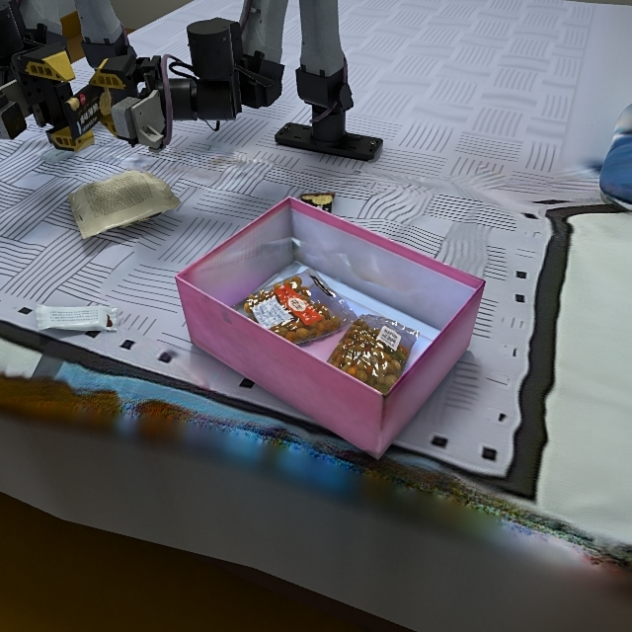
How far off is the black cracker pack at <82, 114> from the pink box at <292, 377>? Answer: 49.0 cm
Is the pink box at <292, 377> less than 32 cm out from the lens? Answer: No
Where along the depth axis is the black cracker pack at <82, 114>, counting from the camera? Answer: 81.8 cm
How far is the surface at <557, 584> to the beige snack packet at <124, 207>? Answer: 76.1 cm
